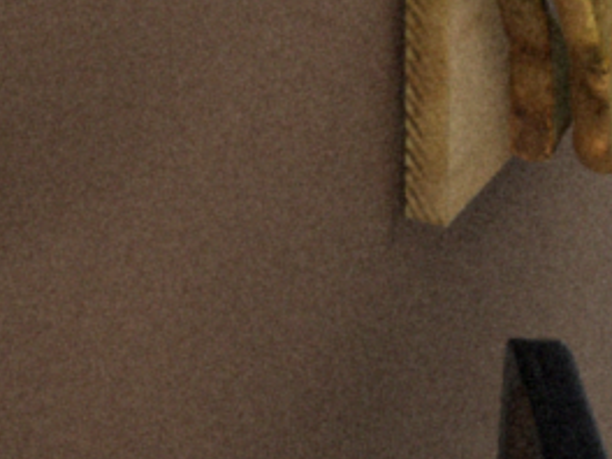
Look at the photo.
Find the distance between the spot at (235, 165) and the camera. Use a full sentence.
Seen from the camera, the spot at (235, 165) lies at a depth of 0.43 m.
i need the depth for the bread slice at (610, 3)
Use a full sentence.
The camera depth at the bread slice at (610, 3) is 0.51 m.
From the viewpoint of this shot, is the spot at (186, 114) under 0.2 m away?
Nope
